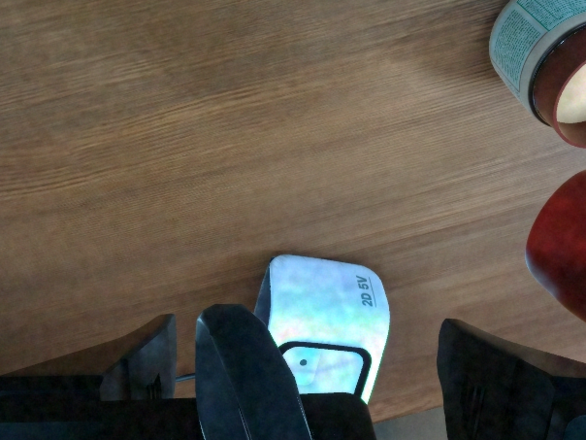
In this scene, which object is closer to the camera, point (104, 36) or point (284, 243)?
point (104, 36)

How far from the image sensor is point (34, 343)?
487mm

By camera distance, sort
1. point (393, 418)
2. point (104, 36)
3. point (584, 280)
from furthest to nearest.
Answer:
point (393, 418), point (104, 36), point (584, 280)

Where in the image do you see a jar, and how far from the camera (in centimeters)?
[578, 61], 30.3 centimeters

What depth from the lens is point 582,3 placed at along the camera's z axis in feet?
1.06

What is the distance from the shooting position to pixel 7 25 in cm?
33.4

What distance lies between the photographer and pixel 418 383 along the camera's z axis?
23.33 inches

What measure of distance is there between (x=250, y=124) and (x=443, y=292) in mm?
226

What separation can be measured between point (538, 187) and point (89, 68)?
0.32 m

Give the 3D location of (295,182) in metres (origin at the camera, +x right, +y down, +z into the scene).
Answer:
(0.002, -0.025, 0.425)

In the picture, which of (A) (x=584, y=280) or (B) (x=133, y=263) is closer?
(A) (x=584, y=280)

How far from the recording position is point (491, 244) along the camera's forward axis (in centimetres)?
48.9

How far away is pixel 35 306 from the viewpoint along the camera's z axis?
463 mm

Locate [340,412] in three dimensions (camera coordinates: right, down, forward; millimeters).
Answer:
(8, 34, 114)

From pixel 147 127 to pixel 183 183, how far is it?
4.6cm

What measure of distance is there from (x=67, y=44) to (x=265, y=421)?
32.6cm

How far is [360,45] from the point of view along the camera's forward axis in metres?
0.37

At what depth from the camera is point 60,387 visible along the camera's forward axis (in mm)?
119
